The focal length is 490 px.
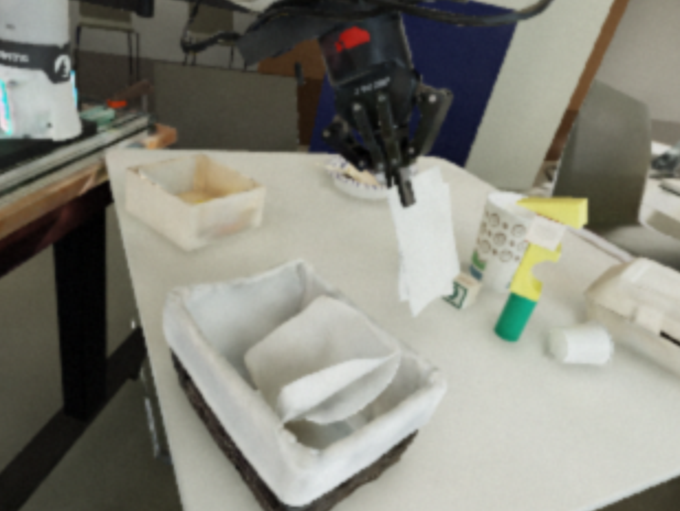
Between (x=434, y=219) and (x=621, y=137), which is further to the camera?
(x=621, y=137)

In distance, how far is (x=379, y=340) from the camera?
0.338 m

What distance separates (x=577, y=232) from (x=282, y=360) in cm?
163.8

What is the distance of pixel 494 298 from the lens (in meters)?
0.662

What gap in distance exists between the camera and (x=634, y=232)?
6.159 feet

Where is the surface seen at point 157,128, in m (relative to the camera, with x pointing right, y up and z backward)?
(-0.393, 0.272, -0.987)

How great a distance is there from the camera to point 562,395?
1.722 feet

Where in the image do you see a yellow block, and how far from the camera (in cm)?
(568, 214), 50.2 cm

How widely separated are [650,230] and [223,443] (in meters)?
1.982

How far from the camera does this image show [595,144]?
5.802 feet

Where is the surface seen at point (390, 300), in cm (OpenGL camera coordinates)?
(5.5, -5.1, -60.0)

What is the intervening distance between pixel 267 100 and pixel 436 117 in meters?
1.041

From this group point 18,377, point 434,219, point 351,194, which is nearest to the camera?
point 434,219

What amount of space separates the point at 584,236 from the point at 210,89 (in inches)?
52.02

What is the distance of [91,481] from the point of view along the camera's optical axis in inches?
41.17

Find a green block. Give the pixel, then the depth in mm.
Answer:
[520,316], 565 mm

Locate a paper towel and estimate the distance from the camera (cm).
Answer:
(295, 366), 38.0 cm

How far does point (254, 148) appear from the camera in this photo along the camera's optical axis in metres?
1.351

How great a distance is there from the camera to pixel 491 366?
537 mm

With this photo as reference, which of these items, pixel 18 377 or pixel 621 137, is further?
pixel 621 137

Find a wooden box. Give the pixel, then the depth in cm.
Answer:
(232, 203), 61.3 cm
